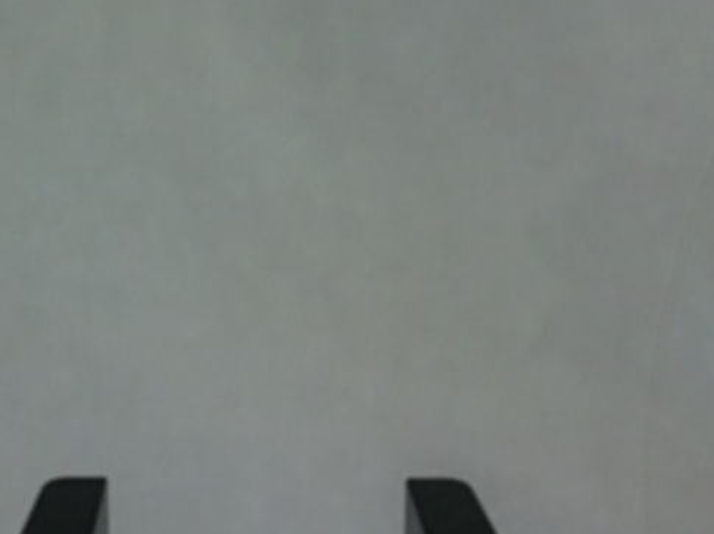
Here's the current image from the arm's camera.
[request] Verify: pixel column 22, row 339 has smaller depth from the camera than pixel column 295, row 237. Return a boolean.
[reply] false
[request] Of pixel column 357, row 184 and pixel column 142, row 489, which sits deeper in the scene?
[reply] pixel column 142, row 489
[request] How far into the scene is pixel column 234, row 261, counting from the camera, in cm?
[reply] 22.0
[request] distance camera pixel column 292, row 297
Give it in cm.
[reply] 21.6
[request] From the camera, how far is pixel column 284, row 155, in cm?
[reply] 21.1
